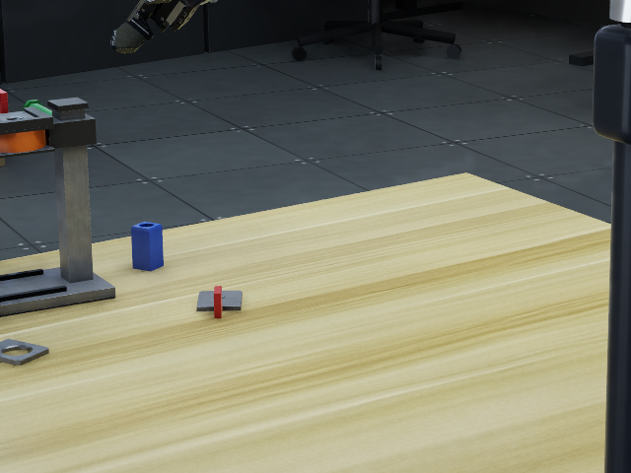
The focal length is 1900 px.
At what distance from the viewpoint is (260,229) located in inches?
85.85

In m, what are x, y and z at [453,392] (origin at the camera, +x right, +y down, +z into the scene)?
(0.120, 0.136, 1.657)

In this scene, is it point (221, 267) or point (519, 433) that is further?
point (221, 267)

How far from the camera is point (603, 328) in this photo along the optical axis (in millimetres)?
1819

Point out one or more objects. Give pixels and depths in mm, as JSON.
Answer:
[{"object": "small plate", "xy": [207, 302], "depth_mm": 1900}, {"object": "blue block", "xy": [145, 249], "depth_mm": 2019}, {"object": "large plate", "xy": [16, 346], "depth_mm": 1781}]

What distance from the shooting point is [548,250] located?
2.077 metres

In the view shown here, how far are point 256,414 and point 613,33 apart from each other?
96.6 cm

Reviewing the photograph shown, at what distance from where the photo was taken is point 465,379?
5.538 ft

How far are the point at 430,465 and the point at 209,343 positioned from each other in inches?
14.16

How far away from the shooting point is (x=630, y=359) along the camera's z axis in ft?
2.361

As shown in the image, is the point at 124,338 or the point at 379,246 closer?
the point at 124,338

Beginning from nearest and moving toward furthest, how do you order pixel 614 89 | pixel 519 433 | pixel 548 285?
1. pixel 614 89
2. pixel 519 433
3. pixel 548 285

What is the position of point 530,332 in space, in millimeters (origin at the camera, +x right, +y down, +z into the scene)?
(205, 92, 1811)

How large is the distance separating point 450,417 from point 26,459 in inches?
13.96

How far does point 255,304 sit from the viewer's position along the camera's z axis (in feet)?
6.256

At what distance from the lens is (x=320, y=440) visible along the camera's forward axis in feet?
5.099

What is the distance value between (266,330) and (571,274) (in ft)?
1.173

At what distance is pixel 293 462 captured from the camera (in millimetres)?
1511
